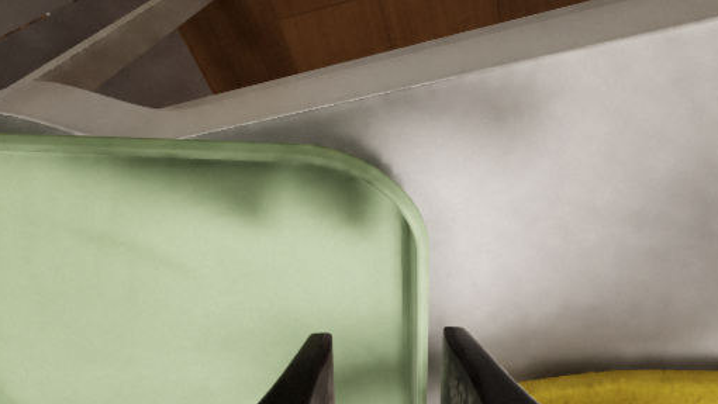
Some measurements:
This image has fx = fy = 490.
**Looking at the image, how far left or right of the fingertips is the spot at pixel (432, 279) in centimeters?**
Right 1.8 cm

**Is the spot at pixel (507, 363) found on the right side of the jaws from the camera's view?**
Yes

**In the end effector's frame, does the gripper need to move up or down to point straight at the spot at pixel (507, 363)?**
Down

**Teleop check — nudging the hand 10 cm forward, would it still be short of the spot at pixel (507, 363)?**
No

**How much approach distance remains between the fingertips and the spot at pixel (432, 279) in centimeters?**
Approx. 6.1 cm

